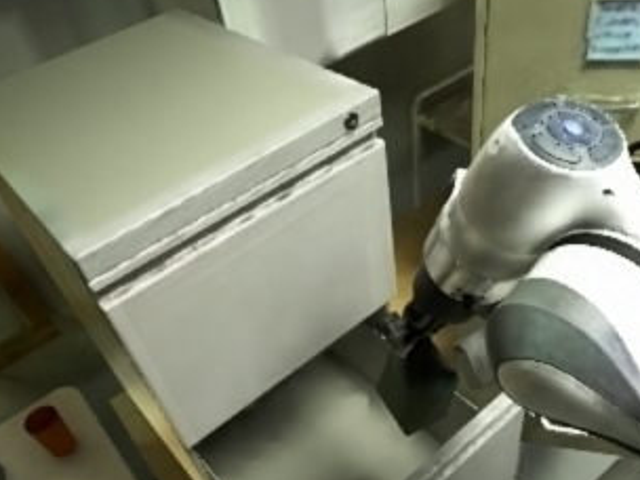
Looking through the camera, the light grey filing cabinet located at (x=173, y=243) is about 60.9 centimeters away.
The range from the camera to the paper note located at (x=609, y=34) is 83.2 centimeters.
The camera depth at the red tumbler located at (x=53, y=436) is 134.7 centimeters.
The spot at pixel (x=544, y=335) lies at roughly 35.7 centimeters from the camera.
